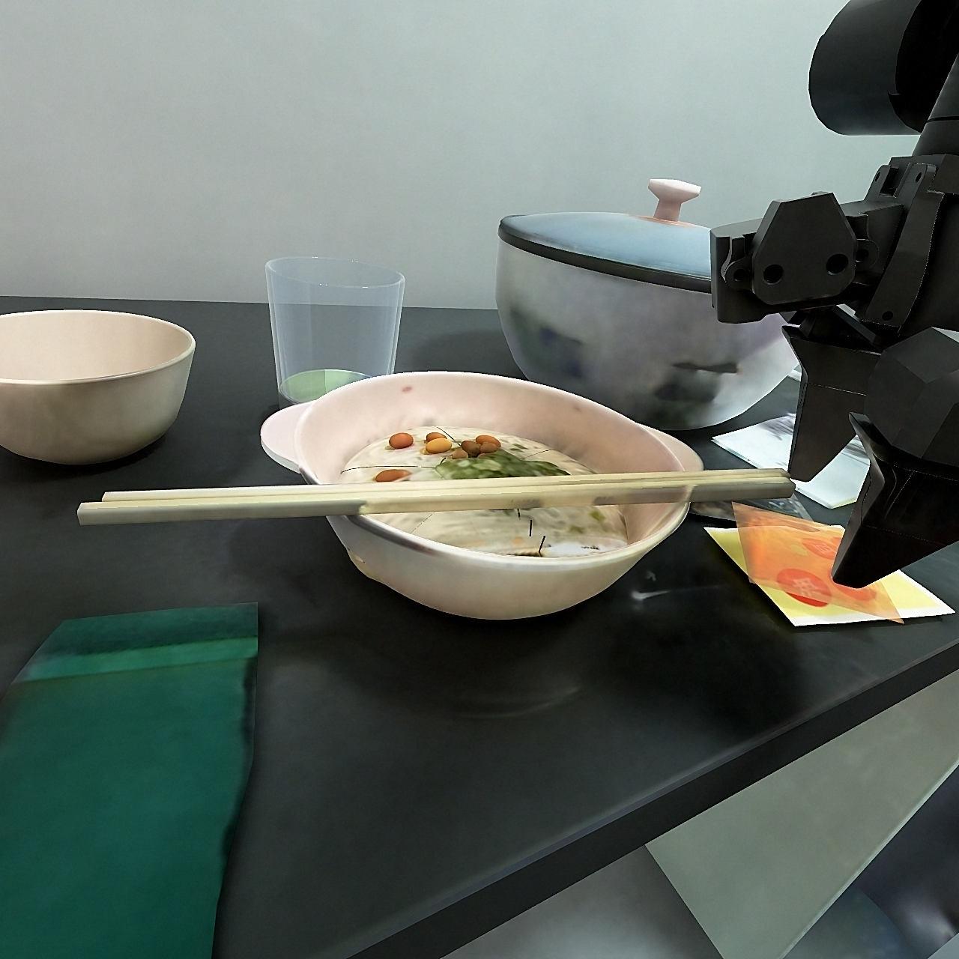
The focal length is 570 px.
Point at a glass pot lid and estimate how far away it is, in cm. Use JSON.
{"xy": [644, 247], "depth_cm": 34.2}
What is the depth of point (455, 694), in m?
0.19
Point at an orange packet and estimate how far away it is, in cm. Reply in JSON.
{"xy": [784, 556], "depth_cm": 26.2}
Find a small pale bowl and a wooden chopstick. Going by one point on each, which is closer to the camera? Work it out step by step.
Small pale bowl: pixel (112, 380), depth: about 24.2 cm
Wooden chopstick: pixel (625, 496), depth: about 19.9 cm
Comparison: 19.9 < 24.2
Closer: wooden chopstick
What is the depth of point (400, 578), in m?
0.19
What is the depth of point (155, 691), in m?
0.17
